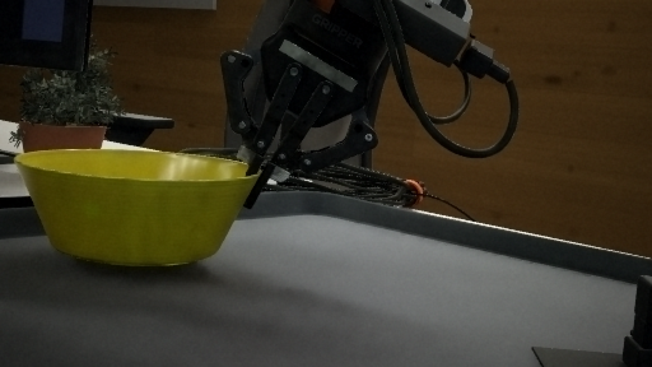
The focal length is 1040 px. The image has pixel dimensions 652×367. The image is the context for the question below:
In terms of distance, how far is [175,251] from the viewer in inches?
27.99

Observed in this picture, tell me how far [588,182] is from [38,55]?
1777 mm

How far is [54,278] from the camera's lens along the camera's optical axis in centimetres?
70.4

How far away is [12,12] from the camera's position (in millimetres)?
1074

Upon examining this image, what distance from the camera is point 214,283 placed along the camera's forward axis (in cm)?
72.6

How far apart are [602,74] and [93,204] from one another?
2.040 metres

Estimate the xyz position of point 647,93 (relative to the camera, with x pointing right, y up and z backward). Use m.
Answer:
(0.758, 0.212, -2.447)

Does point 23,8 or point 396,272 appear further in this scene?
point 23,8

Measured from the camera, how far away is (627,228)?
2494mm

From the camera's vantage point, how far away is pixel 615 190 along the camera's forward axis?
251.2 centimetres

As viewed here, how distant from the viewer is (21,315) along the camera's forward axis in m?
0.605

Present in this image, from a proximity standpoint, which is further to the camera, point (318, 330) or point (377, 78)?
point (377, 78)

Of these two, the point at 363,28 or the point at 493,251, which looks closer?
the point at 363,28

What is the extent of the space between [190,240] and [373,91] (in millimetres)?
1560

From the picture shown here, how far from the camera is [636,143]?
2471 millimetres

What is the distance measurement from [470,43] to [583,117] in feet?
6.517

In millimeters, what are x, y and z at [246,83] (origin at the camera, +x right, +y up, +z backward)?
(-150, 189, -1957)
